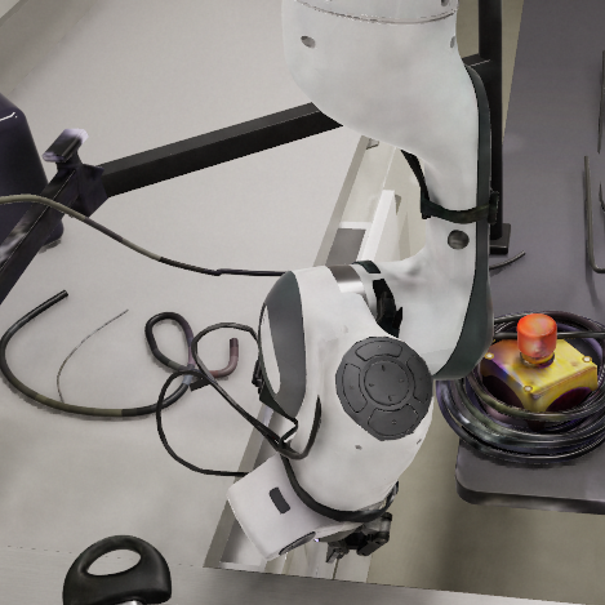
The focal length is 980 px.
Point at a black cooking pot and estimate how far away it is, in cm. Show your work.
Position in the image: (155, 587)
Edge pixels: (63, 584), (167, 563)
Size in the image = sqrt((167 - 63)^2 + (584 - 563)^2) = 106 px
Real size: about 7.9 cm
Distance = focal length * real size / size in the image = 980 * 7.9 / 106 = 73.0 cm
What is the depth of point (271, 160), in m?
1.414
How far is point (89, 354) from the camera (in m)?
1.119
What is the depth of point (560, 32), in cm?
158.4
